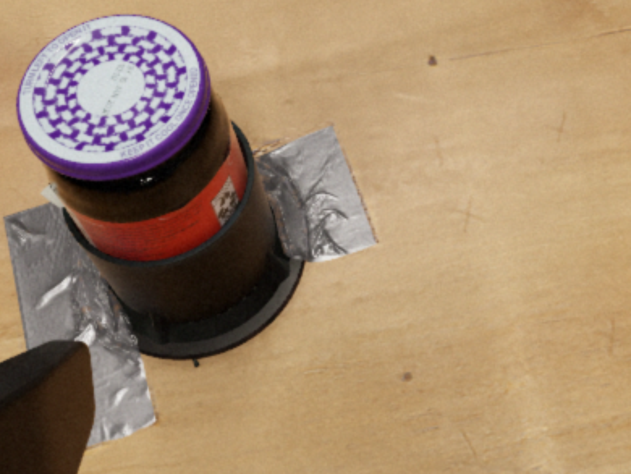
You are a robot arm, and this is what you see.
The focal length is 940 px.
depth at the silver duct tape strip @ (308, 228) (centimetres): 44.4
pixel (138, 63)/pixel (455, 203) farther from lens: pixel (455, 203)
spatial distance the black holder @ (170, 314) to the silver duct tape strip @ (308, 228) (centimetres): 7.6
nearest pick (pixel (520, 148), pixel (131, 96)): pixel (131, 96)
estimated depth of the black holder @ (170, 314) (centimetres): 41.2
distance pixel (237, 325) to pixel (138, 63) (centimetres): 13.9
